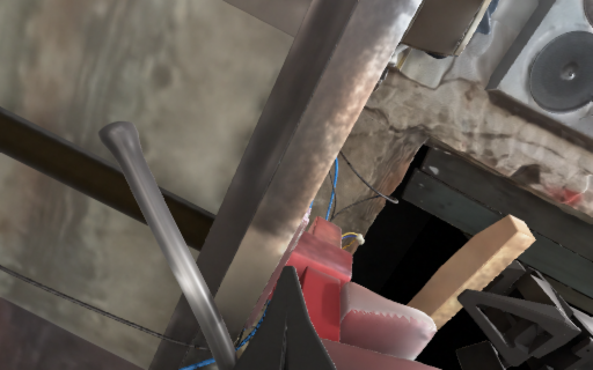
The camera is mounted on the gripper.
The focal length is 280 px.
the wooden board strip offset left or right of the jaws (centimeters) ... right: 17.0
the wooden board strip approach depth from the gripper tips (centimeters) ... 9.8
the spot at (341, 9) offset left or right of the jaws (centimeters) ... right: 3.2
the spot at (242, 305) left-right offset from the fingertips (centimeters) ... left: 4.3
